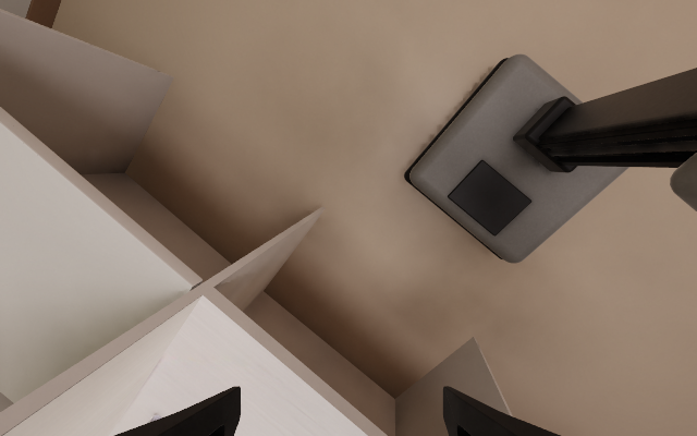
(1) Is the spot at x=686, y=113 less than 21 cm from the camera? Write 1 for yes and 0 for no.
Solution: 0
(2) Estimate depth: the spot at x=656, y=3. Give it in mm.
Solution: Somewhere near 786 mm.
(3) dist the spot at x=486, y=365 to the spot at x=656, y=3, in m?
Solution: ~1.29 m
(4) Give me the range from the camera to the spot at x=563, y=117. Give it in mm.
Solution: 629 mm.
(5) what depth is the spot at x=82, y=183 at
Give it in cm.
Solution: 39 cm from the camera.
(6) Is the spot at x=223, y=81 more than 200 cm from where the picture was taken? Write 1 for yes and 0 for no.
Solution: 0
